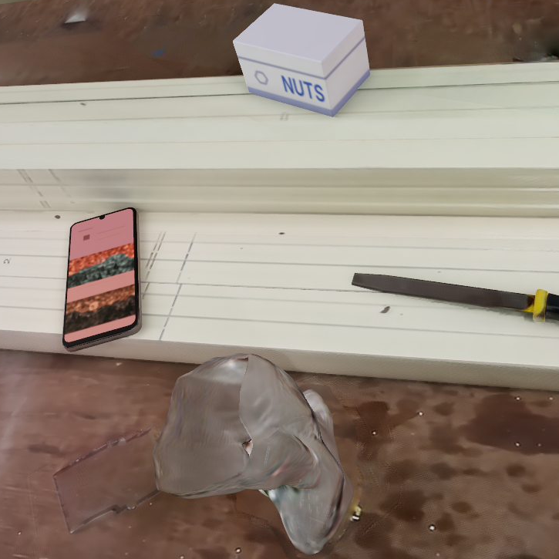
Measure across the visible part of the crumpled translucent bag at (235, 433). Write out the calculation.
Physical size ≈ 14.8 cm
Edge pixels: (169, 405), (352, 485)
Size in the image = sqrt((352 - 169)^2 + (485 - 405)^2) = 200 px
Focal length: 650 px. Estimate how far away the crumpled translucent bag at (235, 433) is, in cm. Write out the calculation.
Depth = focal length * physical size / size in the image = 650 * 14.8 / 200 = 48.1 cm
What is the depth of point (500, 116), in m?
0.695
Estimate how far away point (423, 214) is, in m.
0.625
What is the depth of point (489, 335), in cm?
53.2
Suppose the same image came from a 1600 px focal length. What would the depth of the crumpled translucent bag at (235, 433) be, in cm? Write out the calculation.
Depth = focal length * physical size / size in the image = 1600 * 14.8 / 200 = 118.4 cm
